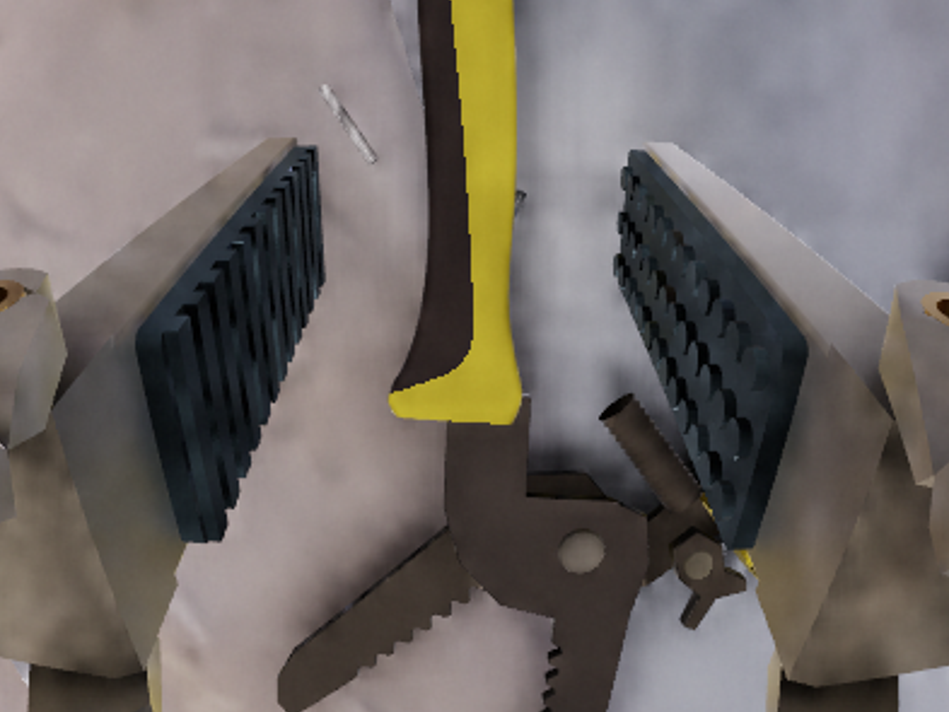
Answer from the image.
In the direction the fingers point, how far is pixel <525, 97> ahead of the jaws? Tell me briefly.
Something like 28 millimetres.

In the direction the gripper is pointing, how far off is pixel <254, 109>? Tell me briefly.
31 millimetres in the pointing direction.

How far should you strafe to line up with pixel <525, 97>? Tell me briefly.
Maybe 9 millimetres to the right.

does the gripper's pointing line pass within 20 millimetres of pixel <254, 109>
Yes or no?
No.

wrist cam: pixel <525, 97> above or below the jaws' center line, how far
Answer in a sentence.
Offset is 11 millimetres up.

